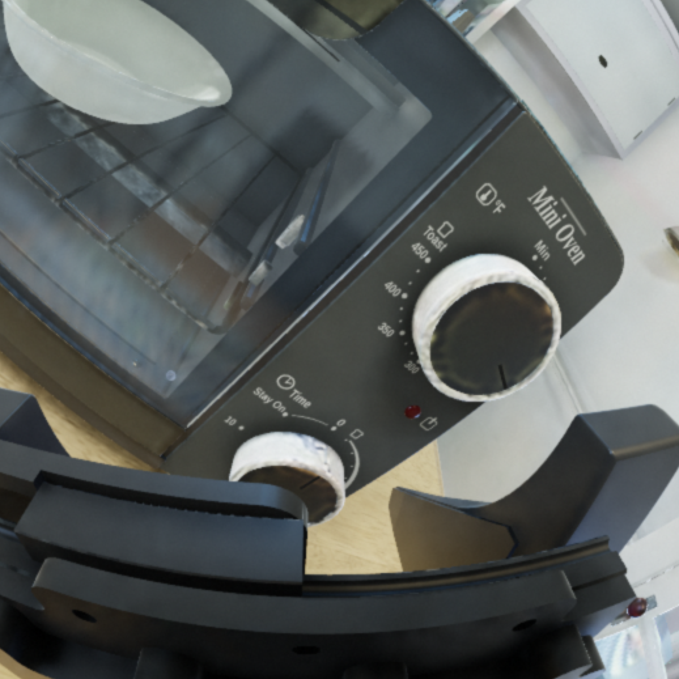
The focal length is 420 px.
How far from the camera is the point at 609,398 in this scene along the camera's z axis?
1206 mm

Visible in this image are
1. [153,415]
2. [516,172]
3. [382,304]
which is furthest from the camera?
[153,415]

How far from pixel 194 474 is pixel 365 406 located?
79 millimetres

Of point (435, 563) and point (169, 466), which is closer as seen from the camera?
point (435, 563)

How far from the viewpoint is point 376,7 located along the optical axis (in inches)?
3.18

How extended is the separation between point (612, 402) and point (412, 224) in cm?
140.7

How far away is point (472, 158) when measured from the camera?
103mm

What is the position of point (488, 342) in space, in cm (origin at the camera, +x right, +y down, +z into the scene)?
(4.1, 0.2, 11.2)

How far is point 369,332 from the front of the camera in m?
0.13

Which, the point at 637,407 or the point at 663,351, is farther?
the point at 663,351

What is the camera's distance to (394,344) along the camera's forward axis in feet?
0.43

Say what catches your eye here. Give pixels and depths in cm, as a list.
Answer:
- black toaster oven (9,76): 8.1 cm

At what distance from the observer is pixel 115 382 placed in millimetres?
138

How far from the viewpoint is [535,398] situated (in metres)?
1.45

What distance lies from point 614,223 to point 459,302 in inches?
73.77

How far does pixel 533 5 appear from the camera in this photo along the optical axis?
3.894ft

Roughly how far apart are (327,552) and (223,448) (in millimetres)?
119

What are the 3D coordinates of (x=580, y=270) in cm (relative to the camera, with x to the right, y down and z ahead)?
(7.7, -2.0, 12.0)
